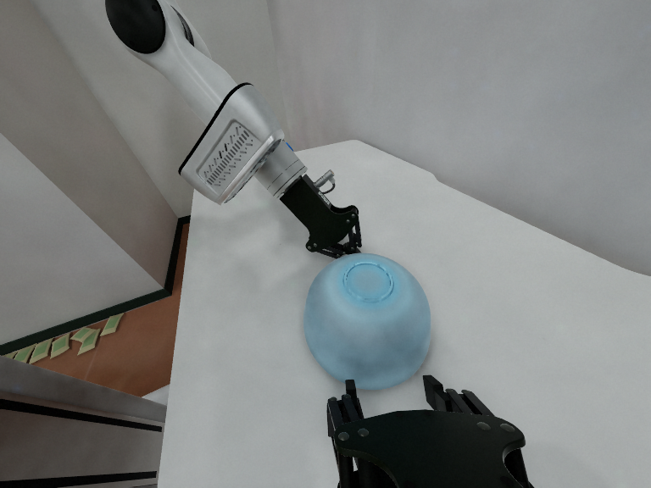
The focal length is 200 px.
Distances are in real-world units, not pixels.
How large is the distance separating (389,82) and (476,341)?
664 millimetres

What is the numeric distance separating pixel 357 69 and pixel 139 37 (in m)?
0.692

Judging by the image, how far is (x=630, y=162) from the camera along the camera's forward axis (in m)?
0.256

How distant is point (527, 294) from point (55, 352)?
181.8cm

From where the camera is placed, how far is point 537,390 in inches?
7.18

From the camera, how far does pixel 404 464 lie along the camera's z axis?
0.264 ft

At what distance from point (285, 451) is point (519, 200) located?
1.709ft

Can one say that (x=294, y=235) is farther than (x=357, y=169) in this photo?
No

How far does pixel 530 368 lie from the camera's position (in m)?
0.195

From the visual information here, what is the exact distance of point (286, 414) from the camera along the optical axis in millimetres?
182

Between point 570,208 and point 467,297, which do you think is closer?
point 467,297

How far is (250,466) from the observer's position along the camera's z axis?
6.30 inches

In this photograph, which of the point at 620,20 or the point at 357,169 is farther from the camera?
the point at 357,169

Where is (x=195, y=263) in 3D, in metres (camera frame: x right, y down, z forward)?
(-0.221, 0.034, 0.336)

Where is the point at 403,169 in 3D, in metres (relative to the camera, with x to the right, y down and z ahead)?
(0.220, -0.208, 0.555)

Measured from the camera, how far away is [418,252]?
31.9cm

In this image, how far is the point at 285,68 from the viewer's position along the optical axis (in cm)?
127.0
